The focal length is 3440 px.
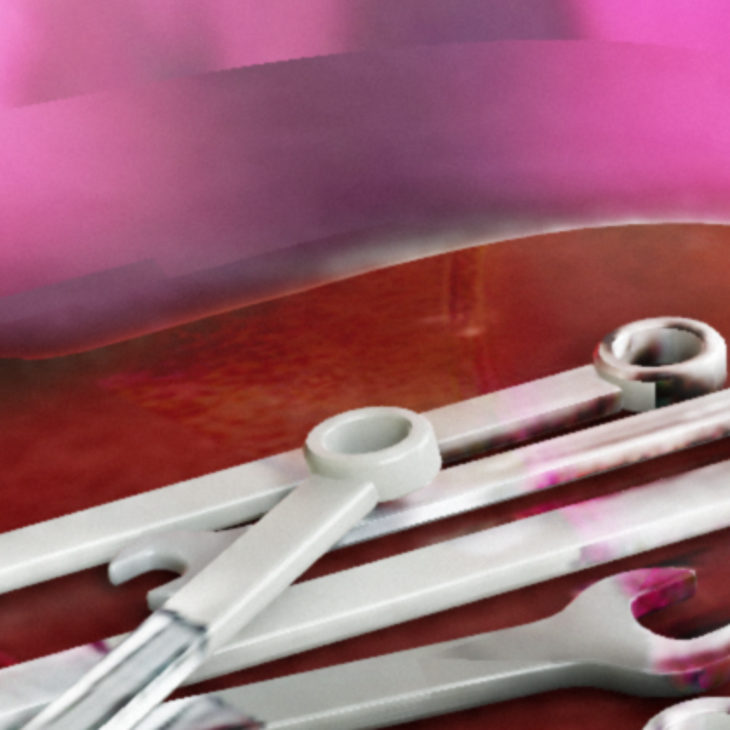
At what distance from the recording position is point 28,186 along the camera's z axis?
1.484ft

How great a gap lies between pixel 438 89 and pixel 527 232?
0.081 ft

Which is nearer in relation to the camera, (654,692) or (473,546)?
(654,692)

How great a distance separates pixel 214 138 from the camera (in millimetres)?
438

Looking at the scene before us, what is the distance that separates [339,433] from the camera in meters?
0.463

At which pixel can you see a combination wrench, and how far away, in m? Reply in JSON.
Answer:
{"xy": [371, 444], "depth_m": 0.464}

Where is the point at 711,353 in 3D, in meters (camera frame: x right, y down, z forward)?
(0.049, -0.002, 0.485)

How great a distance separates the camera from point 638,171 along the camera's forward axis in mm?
404

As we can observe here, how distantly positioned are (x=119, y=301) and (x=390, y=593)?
0.058 meters

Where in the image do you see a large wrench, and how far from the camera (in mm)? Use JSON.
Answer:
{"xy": [544, 539], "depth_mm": 450}

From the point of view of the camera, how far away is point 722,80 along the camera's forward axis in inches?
15.19

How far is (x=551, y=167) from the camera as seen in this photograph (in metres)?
0.414

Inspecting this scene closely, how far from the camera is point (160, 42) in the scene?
1.421 feet

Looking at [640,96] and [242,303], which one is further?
[242,303]

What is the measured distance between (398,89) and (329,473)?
5.9 cm

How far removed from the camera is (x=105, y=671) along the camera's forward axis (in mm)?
419

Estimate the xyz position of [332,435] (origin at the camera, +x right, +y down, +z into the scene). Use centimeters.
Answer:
(-0.4, 0.9, 46.2)

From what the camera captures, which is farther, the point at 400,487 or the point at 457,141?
the point at 400,487

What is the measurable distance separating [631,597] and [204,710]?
0.057 meters
